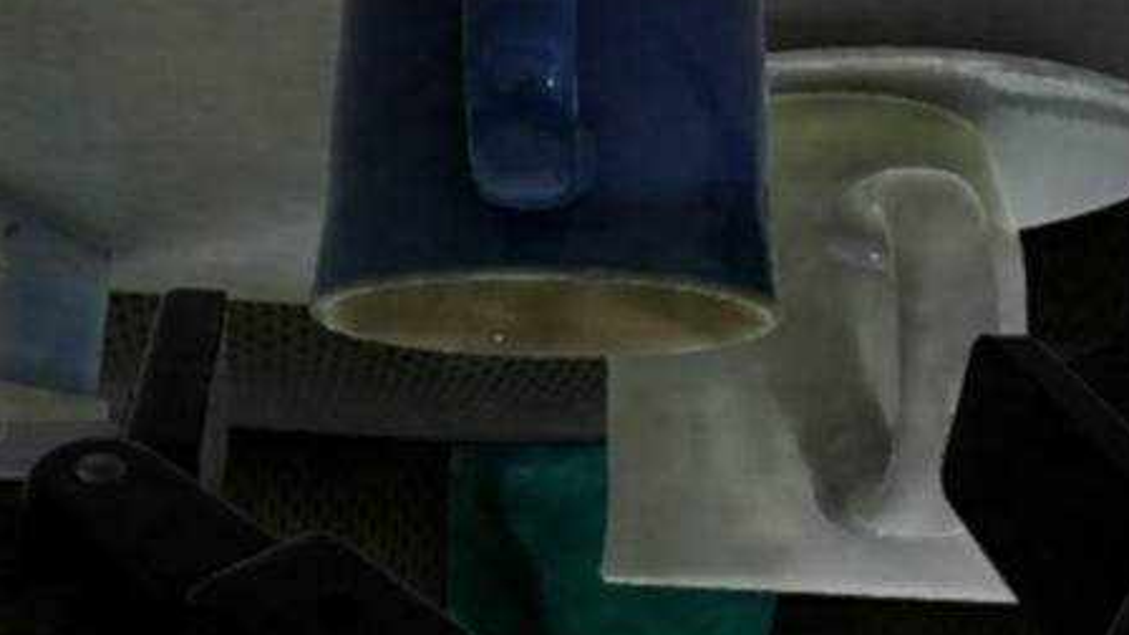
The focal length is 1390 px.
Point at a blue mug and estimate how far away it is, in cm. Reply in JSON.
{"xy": [613, 185], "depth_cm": 15.9}
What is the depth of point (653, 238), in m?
0.158
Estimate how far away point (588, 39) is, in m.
0.162
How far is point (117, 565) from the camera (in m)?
0.101
